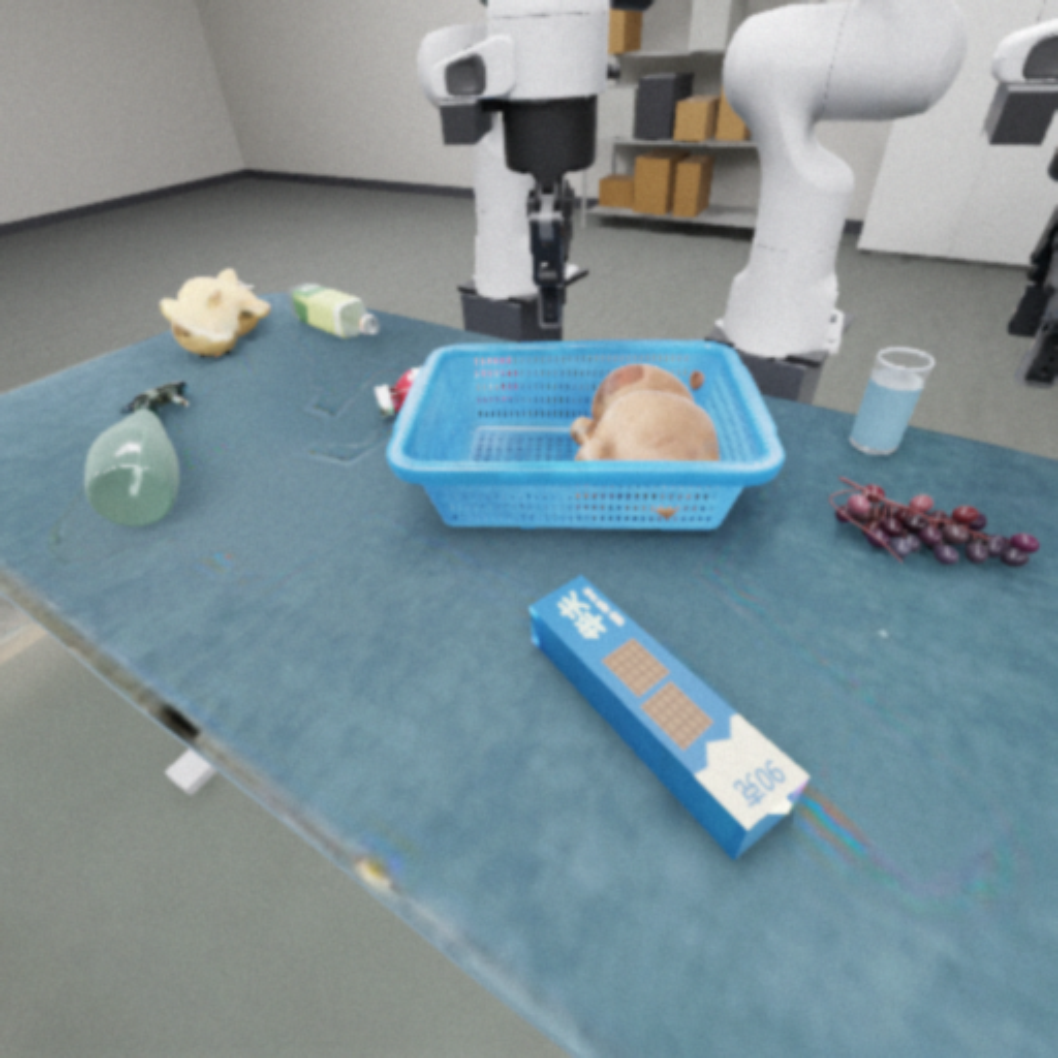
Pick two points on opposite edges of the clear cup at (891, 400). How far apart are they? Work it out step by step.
Real span: about 5.0 cm
Edges: (866, 392), (913, 408)
Span in pixels = sqrt((913 - 866)^2 + (408 - 392)^2) = 50 px
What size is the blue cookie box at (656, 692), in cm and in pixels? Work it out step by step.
Real span: about 21.4 cm
Edges: (560, 587), (776, 824)
Span in pixels = sqrt((776 - 560)^2 + (824 - 587)^2) = 321 px
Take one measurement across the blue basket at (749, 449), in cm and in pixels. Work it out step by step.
Real span: about 34.6 cm
Edges: (393, 434), (776, 434)
Span in pixels = 776 - 393 = 383 px
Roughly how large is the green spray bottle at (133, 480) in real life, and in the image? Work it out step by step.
Real span: about 11.7 cm
Edges: (107, 427), (154, 522)
Span in pixels = sqrt((154 - 107)^2 + (522 - 427)^2) = 106 px
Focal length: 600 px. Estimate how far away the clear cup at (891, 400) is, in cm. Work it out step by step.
Depth = focal length * real span / span in pixels = 600 * 5.0 / 50 = 60.0 cm
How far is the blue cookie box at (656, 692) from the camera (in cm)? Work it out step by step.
Depth = focal length * real span / span in pixels = 600 * 21.4 / 321 = 40.0 cm
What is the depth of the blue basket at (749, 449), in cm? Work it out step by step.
Depth = focal length * real span / span in pixels = 600 * 34.6 / 383 = 54.2 cm
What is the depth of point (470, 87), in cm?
44.0
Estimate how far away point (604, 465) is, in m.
0.503
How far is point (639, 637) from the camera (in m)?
0.438
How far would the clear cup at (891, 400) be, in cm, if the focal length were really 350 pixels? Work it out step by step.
Depth = focal length * real span / span in pixels = 350 * 5.0 / 50 = 35.0 cm
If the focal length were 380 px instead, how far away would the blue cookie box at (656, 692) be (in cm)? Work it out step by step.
Depth = focal length * real span / span in pixels = 380 * 21.4 / 321 = 25.3 cm
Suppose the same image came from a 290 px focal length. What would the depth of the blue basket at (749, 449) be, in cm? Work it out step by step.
Depth = focal length * real span / span in pixels = 290 * 34.6 / 383 = 26.2 cm
